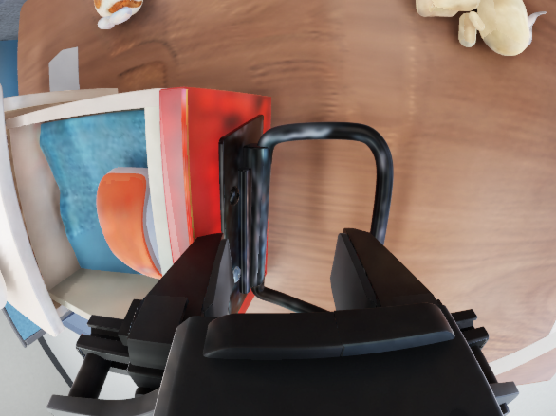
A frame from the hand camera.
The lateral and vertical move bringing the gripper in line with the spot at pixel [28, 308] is sixteen centimetres left and six centimetres down.
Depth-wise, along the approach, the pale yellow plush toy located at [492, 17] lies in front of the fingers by three centimetres.
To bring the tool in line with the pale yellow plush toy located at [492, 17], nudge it right.
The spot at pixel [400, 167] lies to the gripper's right.
